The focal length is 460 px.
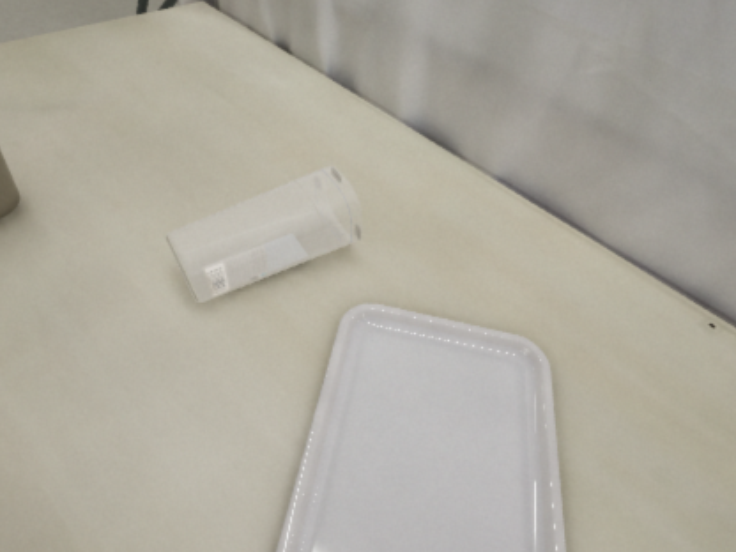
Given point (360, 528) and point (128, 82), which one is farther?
point (128, 82)

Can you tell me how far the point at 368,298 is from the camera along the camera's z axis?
1.498 ft

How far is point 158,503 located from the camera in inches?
12.54

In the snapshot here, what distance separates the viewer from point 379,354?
413 millimetres

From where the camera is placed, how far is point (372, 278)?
0.47 m

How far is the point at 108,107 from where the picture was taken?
2.008 ft

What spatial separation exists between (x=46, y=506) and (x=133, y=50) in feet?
2.17

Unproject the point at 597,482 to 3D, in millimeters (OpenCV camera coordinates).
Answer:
(181, 163, 364)

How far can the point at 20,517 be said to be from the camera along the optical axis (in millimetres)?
304

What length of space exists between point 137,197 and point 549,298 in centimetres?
45.7

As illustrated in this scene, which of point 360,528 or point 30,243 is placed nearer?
point 360,528

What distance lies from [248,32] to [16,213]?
1.658 ft

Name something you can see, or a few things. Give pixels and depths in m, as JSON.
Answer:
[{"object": "clear container", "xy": [248, 245], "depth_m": 0.401}]

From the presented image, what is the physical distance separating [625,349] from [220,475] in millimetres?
385

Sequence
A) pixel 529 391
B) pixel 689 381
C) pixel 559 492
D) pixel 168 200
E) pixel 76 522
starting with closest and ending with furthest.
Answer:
1. pixel 76 522
2. pixel 559 492
3. pixel 529 391
4. pixel 689 381
5. pixel 168 200

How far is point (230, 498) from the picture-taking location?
1.070 ft

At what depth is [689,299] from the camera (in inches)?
19.98

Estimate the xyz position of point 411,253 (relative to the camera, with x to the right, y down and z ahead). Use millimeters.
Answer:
(47, -24, 503)
